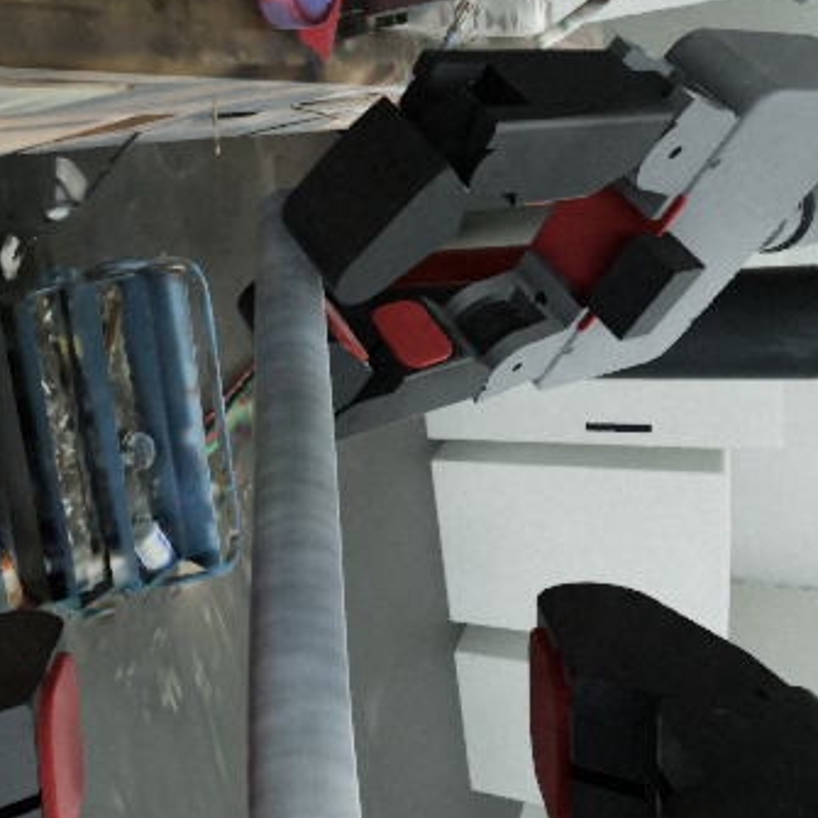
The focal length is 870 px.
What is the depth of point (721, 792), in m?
0.118
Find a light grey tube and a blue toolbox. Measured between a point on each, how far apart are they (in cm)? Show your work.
Light grey tube: at (323, 797), depth ≈ 17.5 cm
Blue toolbox: at (69, 513), depth ≈ 116.0 cm
Gap across the image ≈ 31.7 cm
Depth gap = 116.0 − 17.5 = 98.5 cm
Total distance = √(gap across the image² + depth gap²) = √(31.7² + 98.5²) = 103.5 cm
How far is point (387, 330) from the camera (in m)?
0.371
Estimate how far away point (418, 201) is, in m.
0.269
